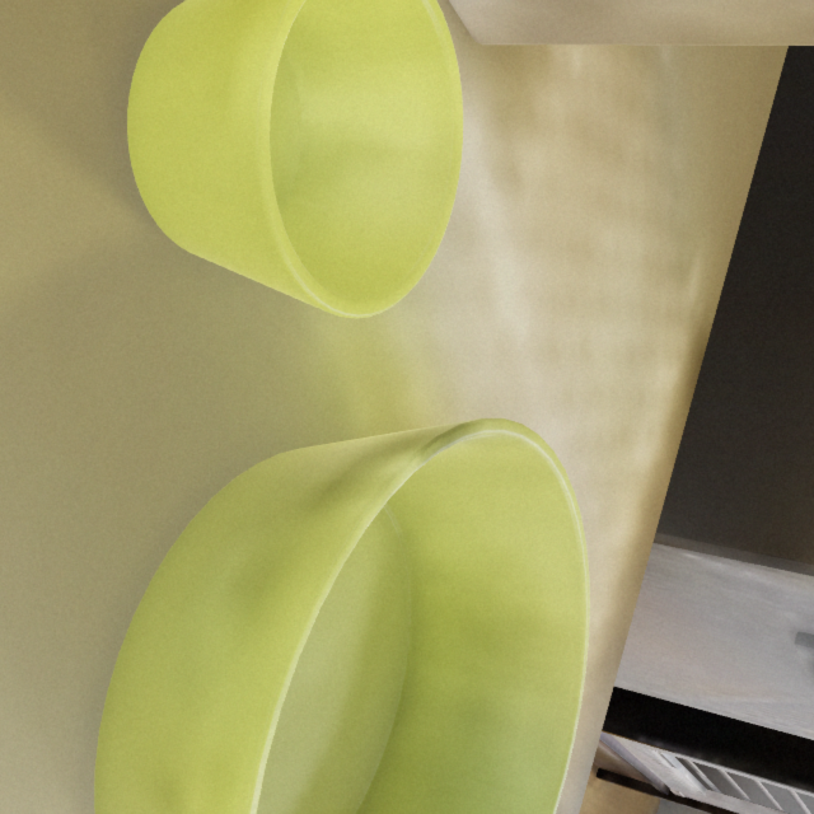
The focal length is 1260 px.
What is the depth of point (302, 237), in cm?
20.6
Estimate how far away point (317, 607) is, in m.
0.17
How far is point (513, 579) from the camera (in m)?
0.26
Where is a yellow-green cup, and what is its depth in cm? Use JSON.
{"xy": [331, 182], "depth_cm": 21.1}
